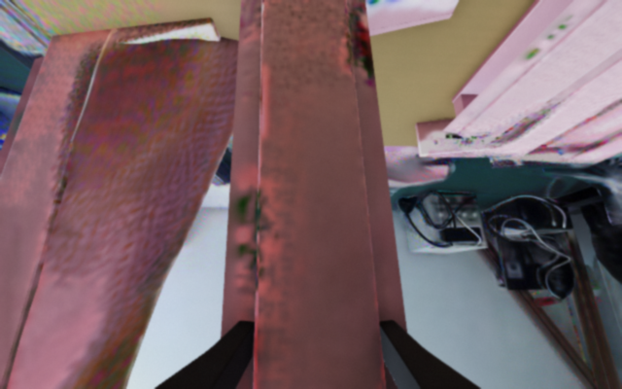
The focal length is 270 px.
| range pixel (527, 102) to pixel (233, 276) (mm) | 235 |
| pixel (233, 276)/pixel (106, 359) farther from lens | pixel (106, 359) |
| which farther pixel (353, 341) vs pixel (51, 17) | pixel (51, 17) |
